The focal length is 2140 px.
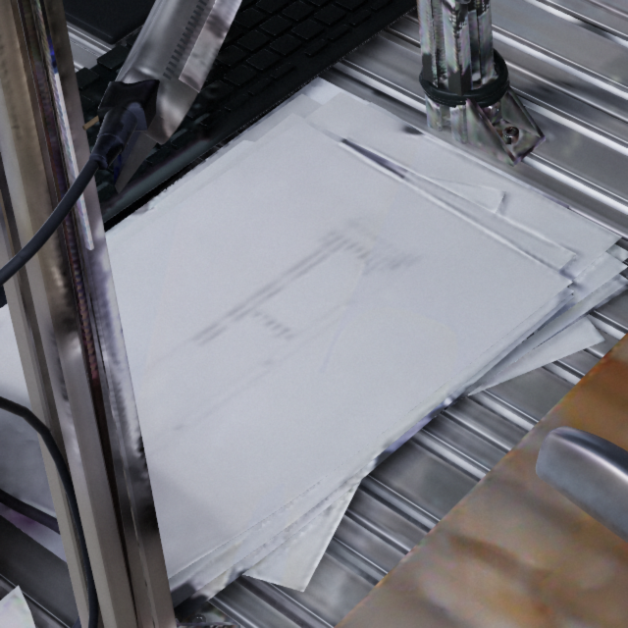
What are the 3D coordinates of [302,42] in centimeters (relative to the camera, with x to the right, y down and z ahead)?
(-0.7, -16.5, 130.5)

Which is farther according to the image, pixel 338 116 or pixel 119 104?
pixel 338 116

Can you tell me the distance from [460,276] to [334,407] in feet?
0.37

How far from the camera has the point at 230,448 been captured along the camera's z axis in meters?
1.07

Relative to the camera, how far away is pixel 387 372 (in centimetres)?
110.3

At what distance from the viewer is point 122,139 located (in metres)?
0.72

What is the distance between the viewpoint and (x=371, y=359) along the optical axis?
3.645 ft

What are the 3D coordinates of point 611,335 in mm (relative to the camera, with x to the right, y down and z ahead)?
(159, 11, 1142)

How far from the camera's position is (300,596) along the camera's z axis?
102.3cm

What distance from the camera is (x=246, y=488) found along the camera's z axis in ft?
3.45

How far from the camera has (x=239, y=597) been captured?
3.368ft

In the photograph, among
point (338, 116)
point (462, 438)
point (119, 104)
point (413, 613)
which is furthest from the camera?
point (338, 116)

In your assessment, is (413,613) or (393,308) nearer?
(413,613)

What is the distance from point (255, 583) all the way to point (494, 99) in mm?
340

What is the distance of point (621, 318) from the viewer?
1133mm

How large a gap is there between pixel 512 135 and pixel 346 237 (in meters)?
0.13

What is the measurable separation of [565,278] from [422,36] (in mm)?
174
